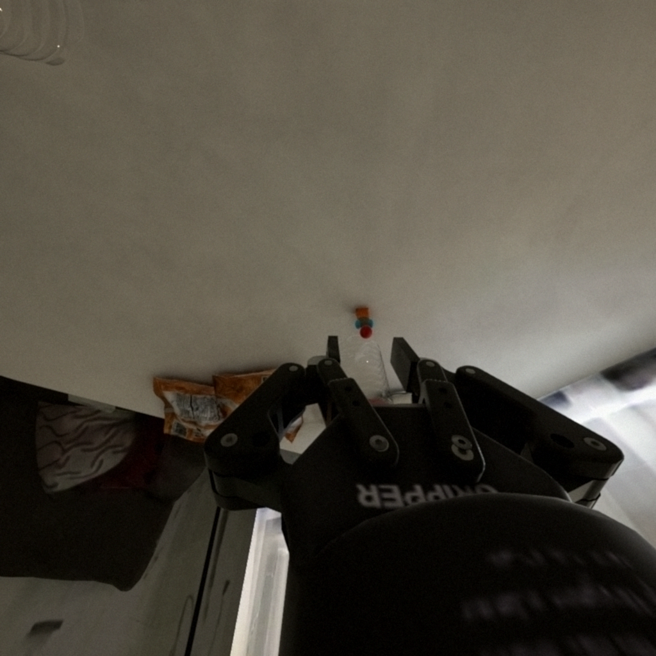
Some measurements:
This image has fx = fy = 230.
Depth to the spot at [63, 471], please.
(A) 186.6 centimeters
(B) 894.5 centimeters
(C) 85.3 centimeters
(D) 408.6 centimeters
C
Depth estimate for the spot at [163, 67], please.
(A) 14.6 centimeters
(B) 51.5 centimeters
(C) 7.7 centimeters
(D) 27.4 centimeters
A
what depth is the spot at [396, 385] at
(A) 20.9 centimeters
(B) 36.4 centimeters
B
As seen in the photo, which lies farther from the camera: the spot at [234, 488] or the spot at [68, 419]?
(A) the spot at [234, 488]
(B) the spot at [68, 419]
B
